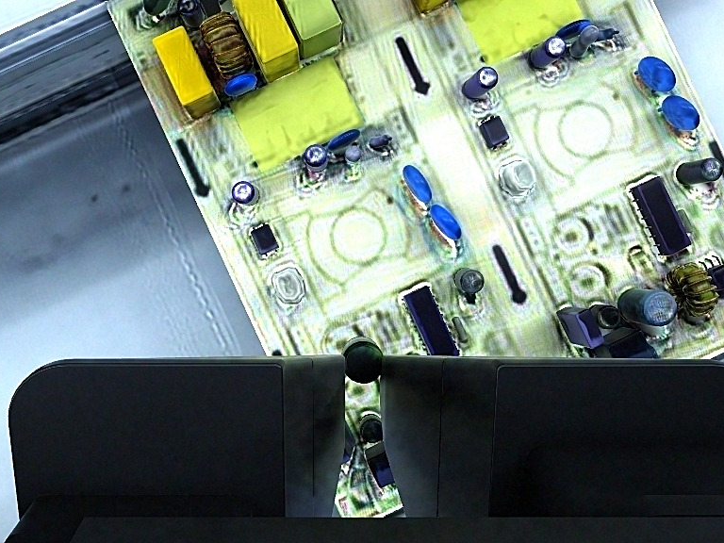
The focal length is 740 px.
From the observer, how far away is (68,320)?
9.36 inches

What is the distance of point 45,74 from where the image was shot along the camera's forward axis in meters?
0.207

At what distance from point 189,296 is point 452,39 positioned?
0.116 m

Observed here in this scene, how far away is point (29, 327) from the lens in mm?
237

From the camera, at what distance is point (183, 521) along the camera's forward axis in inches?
2.00

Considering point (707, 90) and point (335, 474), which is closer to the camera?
point (335, 474)

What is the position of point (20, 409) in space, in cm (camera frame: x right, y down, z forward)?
(-3.6, 1.4, 7.6)

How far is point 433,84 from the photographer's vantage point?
0.619 ft

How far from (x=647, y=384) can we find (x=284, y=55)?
0.121 m

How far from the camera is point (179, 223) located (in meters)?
0.240

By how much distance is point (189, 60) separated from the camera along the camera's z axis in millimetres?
171

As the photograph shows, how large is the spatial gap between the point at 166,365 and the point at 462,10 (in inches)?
5.68

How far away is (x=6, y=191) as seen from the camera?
23.7 centimetres

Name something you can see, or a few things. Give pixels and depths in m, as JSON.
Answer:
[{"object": "short dark capacitor", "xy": [361, 356], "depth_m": 0.144}]

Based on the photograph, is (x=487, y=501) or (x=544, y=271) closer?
(x=487, y=501)

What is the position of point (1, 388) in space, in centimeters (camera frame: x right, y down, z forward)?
(-11.7, 3.8, 23.6)

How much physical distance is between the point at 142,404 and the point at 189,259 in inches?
6.63

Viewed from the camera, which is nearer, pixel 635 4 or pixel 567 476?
pixel 567 476
